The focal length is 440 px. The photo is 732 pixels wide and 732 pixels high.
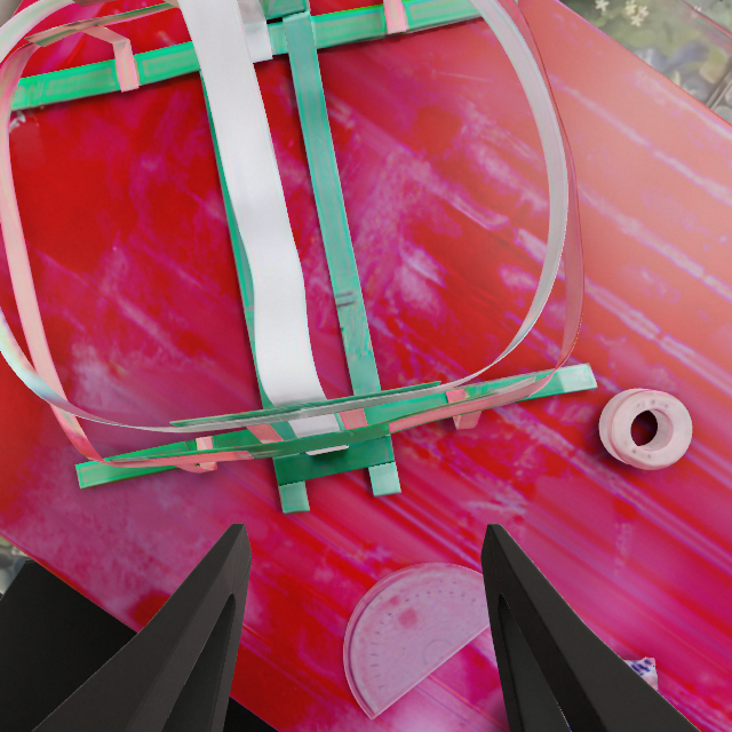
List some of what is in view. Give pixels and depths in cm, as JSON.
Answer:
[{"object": "translucent protractor", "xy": [382, 622], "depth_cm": 24.9}, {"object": "pale pink tape roll", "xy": [646, 456], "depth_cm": 23.2}]

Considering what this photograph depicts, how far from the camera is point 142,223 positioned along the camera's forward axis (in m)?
0.248

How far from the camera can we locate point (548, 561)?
24.8 centimetres

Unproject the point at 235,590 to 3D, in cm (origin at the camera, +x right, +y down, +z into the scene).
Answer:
(-3.0, 5.1, 10.0)

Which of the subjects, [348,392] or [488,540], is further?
[348,392]

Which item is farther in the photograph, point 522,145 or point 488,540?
point 522,145

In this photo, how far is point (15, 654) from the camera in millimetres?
515

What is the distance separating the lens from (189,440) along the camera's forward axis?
0.247 metres

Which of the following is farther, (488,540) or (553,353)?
(553,353)

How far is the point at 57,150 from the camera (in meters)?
0.248

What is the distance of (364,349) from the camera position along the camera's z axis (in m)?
0.244

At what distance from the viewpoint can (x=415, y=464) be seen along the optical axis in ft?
0.815

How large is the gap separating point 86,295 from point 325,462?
16.5cm

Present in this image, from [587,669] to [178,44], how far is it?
0.318m

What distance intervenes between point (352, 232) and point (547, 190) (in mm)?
110

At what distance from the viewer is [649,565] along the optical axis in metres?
0.247

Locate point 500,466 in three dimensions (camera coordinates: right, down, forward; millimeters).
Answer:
(76, 56, 247)

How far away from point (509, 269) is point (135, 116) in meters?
0.226
